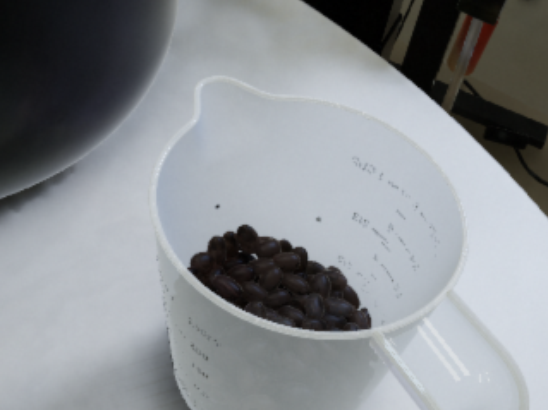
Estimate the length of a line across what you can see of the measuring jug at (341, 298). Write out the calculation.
Actual span ≈ 11.0 cm
Edges: (148, 193), (528, 401)
Span in the image = sqrt((528 - 148)^2 + (401 - 193)^2) = 433 px
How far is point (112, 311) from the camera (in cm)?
24.5
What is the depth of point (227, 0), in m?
0.37
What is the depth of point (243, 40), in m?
0.35
